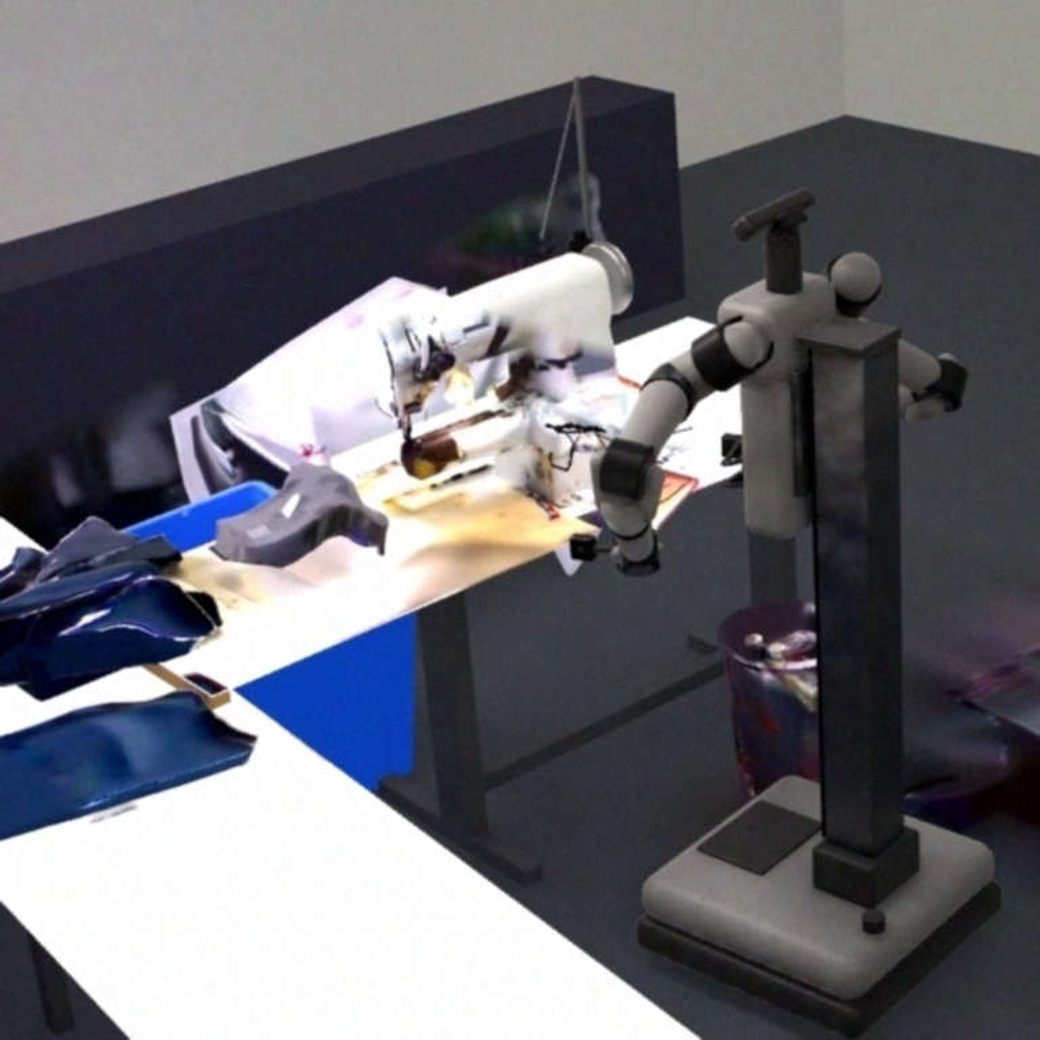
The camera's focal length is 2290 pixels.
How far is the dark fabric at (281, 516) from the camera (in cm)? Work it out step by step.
Real size ≈ 26.1 cm
Opposite edges: (216, 524), (366, 506)
Size in pixels = √((366 − 216)² + (524 − 506)²) = 151 px
Depth = focal length × real size ÷ size in pixels = 2290 × 26.1 ÷ 151 = 395.8 cm
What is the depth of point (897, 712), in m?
3.892
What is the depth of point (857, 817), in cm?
393.2
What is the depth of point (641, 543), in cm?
359.3
